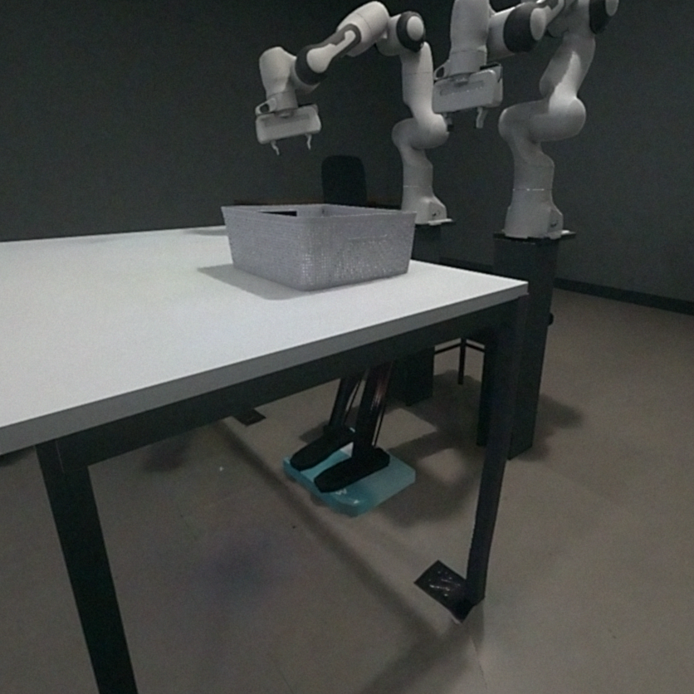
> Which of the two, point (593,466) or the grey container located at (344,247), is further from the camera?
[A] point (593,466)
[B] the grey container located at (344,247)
[A]
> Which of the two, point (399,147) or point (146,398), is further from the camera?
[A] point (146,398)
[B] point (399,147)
[B]
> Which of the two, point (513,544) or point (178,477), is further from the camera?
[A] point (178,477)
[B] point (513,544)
[A]
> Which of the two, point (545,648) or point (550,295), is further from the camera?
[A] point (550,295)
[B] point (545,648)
[A]
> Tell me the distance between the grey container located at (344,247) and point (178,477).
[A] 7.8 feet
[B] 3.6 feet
[B]
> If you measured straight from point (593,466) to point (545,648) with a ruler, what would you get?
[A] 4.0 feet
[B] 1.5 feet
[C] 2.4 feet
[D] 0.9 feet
[C]
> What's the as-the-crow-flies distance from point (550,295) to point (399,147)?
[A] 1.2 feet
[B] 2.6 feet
[B]
